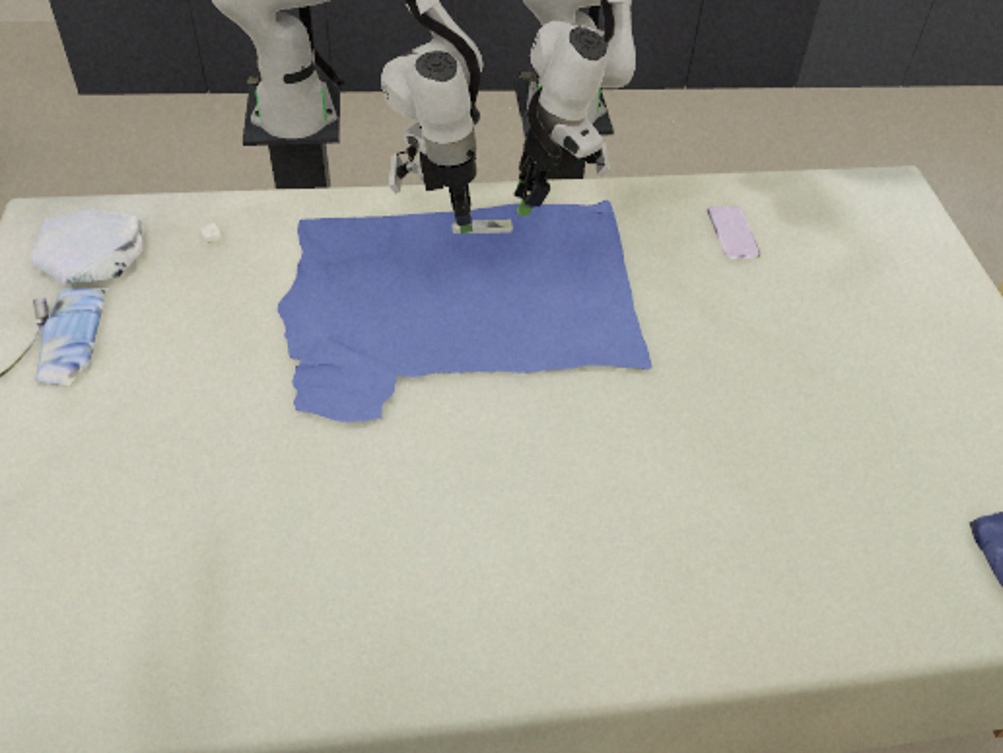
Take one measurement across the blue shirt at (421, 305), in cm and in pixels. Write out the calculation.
Real size ≈ 65.6 cm
Opposite edges: (286, 328), (627, 271)
Size in pixels = √((627 − 286)² + (328 − 271)²) = 346 px
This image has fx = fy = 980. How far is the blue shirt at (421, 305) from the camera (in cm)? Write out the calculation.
Depth = focal length × real size ÷ size in pixels = 980 × 65.6 ÷ 346 = 185.8 cm
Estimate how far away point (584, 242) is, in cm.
198.5
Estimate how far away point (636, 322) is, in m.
1.84
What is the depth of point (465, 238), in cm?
197.2
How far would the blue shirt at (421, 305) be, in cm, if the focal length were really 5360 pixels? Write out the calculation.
Depth = focal length × real size ÷ size in pixels = 5360 × 65.6 ÷ 346 = 1016.2 cm
